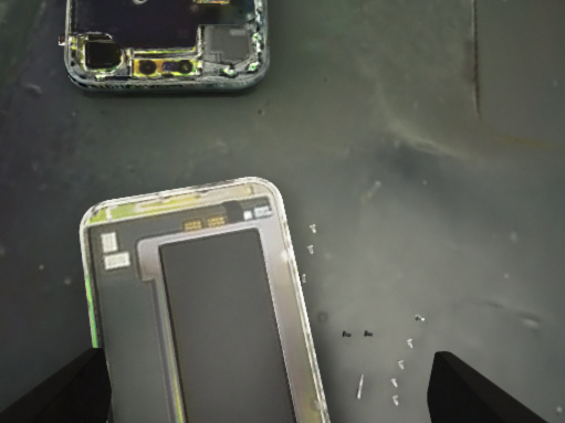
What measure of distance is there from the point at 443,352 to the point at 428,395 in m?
0.01

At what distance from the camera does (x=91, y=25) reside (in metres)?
0.19

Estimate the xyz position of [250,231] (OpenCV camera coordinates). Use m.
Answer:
(-0.012, 0.007, 0.186)

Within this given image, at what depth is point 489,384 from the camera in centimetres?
9.0

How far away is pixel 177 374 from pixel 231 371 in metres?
0.02

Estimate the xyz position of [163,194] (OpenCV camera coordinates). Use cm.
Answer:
(-4.5, -0.6, 18.5)

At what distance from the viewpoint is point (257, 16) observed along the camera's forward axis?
19.8cm

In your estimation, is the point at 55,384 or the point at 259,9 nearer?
the point at 55,384

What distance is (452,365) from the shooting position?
3.86 inches

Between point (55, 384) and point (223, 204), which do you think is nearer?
point (55, 384)

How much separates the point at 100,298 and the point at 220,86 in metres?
0.09

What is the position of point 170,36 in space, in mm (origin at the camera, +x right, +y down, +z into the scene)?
(-44, -68, 191)

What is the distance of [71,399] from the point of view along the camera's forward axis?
8.7 cm

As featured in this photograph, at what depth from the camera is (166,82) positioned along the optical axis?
0.609 feet

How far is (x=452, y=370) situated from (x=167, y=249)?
0.11 m

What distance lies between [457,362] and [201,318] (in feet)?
0.33

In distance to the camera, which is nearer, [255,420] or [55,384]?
[55,384]

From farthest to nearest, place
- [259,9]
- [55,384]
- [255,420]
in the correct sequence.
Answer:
[259,9] → [255,420] → [55,384]

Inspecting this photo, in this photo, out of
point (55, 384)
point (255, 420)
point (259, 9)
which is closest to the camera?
point (55, 384)

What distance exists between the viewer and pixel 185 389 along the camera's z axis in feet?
0.56

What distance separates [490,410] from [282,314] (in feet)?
0.34

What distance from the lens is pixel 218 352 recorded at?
17.5cm

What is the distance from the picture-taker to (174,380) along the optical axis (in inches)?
6.75
